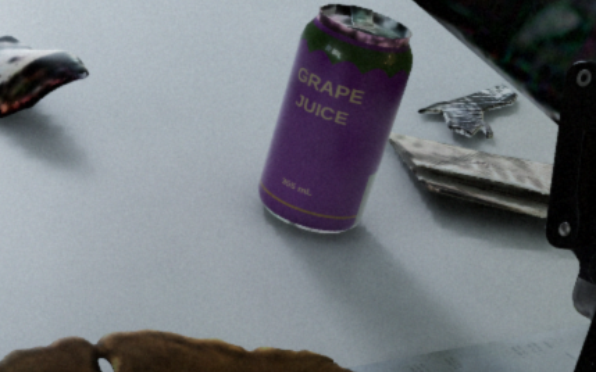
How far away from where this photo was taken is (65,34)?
0.944m

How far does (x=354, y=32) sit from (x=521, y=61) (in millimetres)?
1248

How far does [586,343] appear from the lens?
0.385 m

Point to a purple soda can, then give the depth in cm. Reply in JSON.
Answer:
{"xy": [345, 154], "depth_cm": 70.9}

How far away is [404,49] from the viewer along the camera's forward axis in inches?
27.74

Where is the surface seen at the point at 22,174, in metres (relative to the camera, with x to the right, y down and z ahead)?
(-0.154, -0.007, 0.700)

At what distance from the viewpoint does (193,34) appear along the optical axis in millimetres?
1033

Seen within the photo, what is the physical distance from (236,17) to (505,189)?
35.2 centimetres

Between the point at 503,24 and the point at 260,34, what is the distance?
934 mm

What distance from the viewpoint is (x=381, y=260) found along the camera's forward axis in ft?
2.380

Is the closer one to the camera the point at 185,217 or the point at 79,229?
the point at 79,229

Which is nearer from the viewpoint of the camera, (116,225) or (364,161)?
(116,225)

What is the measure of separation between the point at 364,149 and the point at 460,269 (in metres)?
0.096

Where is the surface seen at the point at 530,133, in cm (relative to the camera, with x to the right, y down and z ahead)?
(18.9, -4.2, 103.1)

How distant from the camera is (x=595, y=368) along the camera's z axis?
384 millimetres

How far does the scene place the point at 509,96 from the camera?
1098 mm

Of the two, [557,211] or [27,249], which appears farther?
[27,249]

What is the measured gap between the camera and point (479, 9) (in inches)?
79.09
